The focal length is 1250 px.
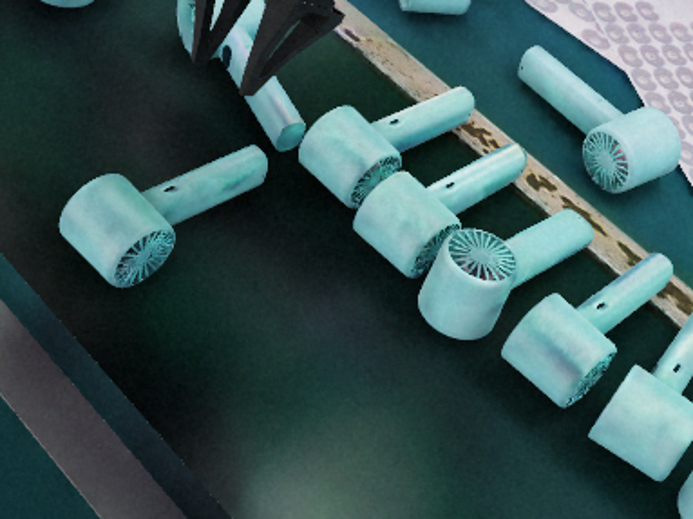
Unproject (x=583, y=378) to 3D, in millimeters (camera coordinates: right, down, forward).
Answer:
(147, 74, 774)

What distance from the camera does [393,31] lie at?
1.032 metres

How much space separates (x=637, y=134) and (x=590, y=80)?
13.2 centimetres

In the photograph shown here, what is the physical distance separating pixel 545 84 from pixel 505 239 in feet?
0.529

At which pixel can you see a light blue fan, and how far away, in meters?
(614, 150), 0.922 meters

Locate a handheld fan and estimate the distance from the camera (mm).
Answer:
(646,438), 751 mm

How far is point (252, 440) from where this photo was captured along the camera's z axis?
0.749 m

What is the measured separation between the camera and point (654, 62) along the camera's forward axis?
106.2cm

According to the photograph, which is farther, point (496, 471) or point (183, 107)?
point (183, 107)

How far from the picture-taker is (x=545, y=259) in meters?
0.855

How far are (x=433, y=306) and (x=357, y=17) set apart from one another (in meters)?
0.321

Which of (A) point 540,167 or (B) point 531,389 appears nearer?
(B) point 531,389

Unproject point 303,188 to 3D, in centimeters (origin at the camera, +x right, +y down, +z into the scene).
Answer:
(-3.1, -5.1, 89.3)

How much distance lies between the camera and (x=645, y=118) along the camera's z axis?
36.70 inches

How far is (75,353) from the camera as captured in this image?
76.6cm

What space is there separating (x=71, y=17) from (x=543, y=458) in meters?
0.498

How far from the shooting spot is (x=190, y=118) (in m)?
0.920

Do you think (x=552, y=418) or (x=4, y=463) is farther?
(x=552, y=418)

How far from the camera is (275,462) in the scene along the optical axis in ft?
2.433
